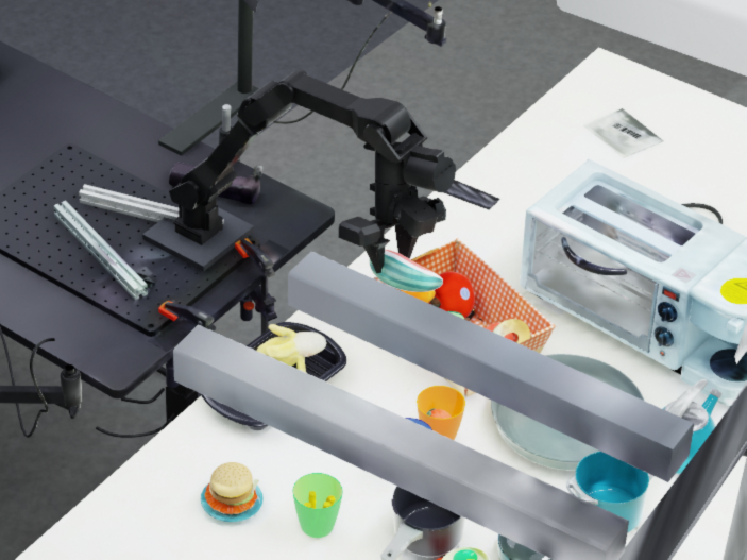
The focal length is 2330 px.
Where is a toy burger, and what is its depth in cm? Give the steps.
Pixel: (220, 491)
Edges: (223, 513), (243, 465)
Apparent size = √((243 - 223)² + (513 - 465)²) = 52 px
Physical size ≈ 8.1 cm
Depth = focal length × physical size / apparent size = 2330 × 8.1 / 52 = 362.9 cm
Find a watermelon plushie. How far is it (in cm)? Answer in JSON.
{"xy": [399, 274], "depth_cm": 370.4}
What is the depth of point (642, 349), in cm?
387.0
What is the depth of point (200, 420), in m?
3.820
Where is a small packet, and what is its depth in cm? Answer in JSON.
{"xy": [618, 129], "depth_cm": 438.5}
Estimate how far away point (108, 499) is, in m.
3.687
